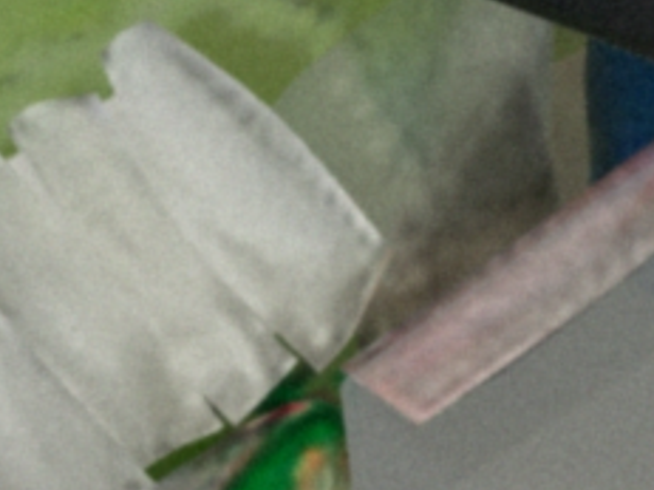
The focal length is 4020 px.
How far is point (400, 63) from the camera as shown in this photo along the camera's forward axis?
3.749 ft

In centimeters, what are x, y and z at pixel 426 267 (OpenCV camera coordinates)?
(2.7, 0.6, 111.2)

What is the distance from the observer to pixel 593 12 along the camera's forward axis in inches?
39.99

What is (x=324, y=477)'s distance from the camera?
1.08m

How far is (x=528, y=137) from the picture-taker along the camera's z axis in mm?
1133

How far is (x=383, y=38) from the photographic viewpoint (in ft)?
3.77

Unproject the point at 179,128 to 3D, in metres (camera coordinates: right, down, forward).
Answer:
(-0.039, -0.031, 1.067)

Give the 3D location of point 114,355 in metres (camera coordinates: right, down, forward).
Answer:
(-0.055, 0.029, 1.051)

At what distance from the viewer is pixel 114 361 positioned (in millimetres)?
1051

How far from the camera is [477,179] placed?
3.684 feet

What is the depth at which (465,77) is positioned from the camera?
113.4cm

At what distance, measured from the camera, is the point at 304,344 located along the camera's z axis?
1056mm
